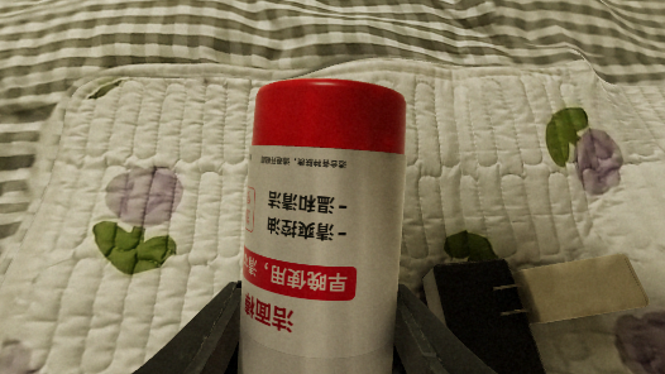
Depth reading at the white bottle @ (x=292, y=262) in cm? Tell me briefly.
The white bottle @ (x=292, y=262) sits 6.9 cm from the camera.
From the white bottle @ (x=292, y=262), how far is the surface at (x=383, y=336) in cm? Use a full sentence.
In the real scene, the white bottle @ (x=292, y=262) and the surface at (x=383, y=336) are separated by 2.5 cm, point to point.
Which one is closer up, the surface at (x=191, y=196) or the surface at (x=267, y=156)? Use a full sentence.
Depth-wise, of the surface at (x=191, y=196) and the surface at (x=267, y=156), the nearer is the surface at (x=267, y=156).
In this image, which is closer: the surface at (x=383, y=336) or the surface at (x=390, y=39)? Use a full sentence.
Of the surface at (x=390, y=39) and the surface at (x=383, y=336), the one nearer the lens is the surface at (x=383, y=336).
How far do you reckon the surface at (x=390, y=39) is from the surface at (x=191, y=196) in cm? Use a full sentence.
From the surface at (x=390, y=39) to the surface at (x=191, y=196) it is 18.7 cm.
